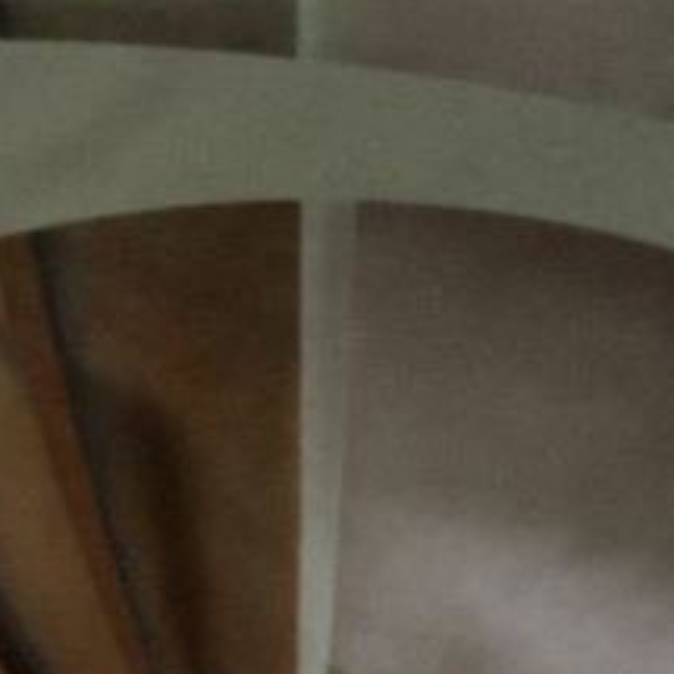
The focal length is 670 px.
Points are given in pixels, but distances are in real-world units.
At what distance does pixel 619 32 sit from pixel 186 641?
0.712 meters

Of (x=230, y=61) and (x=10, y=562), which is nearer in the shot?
(x=230, y=61)

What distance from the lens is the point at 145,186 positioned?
0.060ft

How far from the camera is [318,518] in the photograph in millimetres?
134

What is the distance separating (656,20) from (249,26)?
710 mm

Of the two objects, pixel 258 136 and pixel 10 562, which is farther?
pixel 10 562

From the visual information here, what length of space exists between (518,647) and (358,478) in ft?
0.476

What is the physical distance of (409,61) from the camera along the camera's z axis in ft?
2.566

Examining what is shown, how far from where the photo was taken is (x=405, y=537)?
372 millimetres

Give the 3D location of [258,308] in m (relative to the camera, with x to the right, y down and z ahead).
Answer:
(-0.012, -0.004, 0.102)

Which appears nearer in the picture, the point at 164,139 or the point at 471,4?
the point at 164,139

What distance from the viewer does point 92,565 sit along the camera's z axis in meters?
0.193

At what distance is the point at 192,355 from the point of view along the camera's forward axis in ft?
0.382

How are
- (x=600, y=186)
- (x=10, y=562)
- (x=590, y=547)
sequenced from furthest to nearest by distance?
1. (x=590, y=547)
2. (x=10, y=562)
3. (x=600, y=186)

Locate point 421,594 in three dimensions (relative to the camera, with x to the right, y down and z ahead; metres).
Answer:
(0.047, 0.137, 0.341)

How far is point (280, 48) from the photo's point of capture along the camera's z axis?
0.253 feet

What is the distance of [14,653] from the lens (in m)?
0.354

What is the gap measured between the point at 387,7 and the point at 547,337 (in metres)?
0.471

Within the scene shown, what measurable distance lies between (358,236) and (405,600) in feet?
1.358

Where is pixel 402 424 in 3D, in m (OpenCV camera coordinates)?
(0.044, 0.059, 0.450)

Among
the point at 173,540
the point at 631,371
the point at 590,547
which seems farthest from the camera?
the point at 631,371

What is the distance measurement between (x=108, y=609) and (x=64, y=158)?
223mm

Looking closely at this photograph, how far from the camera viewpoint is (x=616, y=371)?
1.632 ft
